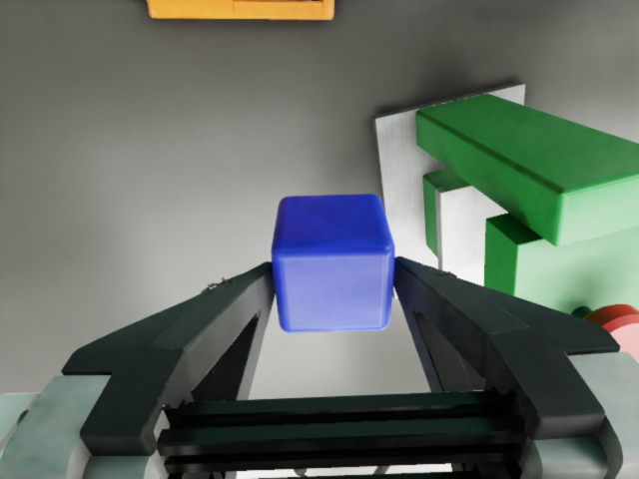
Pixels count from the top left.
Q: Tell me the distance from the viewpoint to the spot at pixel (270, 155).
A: around 31.6 centimetres
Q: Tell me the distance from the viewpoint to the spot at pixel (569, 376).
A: around 7.5 centimetres
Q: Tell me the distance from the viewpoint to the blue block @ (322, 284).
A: around 14.1 centimetres
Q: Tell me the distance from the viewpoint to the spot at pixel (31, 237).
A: around 31.2 centimetres
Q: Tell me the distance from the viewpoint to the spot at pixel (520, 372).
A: around 7.7 centimetres
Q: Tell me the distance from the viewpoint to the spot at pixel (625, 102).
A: around 35.1 centimetres
